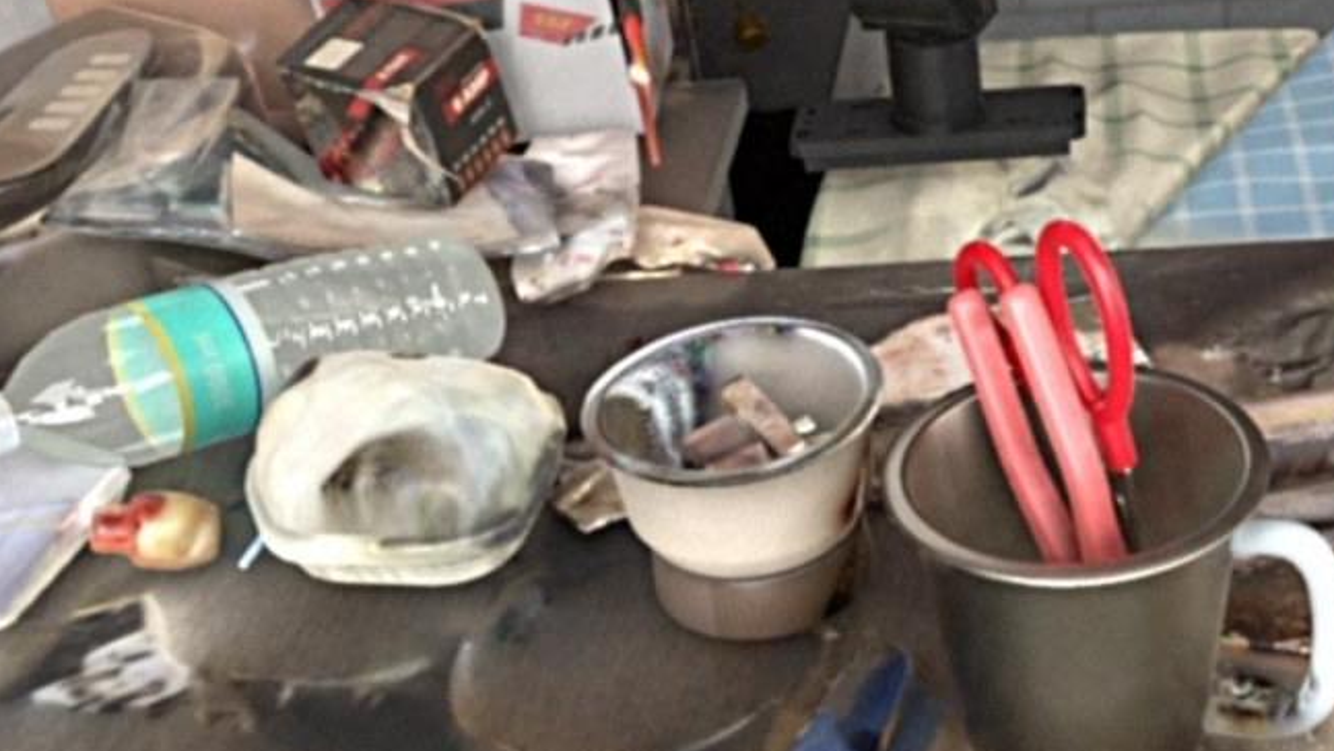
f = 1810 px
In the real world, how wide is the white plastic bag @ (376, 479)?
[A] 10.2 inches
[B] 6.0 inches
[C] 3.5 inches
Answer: [B] 6.0 inches
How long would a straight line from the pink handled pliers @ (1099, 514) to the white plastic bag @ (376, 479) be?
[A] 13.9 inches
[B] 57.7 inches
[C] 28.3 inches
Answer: [A] 13.9 inches
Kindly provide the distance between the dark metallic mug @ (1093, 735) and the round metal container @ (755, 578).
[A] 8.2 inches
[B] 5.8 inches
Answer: [A] 8.2 inches
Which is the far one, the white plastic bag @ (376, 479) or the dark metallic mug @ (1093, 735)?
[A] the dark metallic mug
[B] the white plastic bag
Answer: [B] the white plastic bag
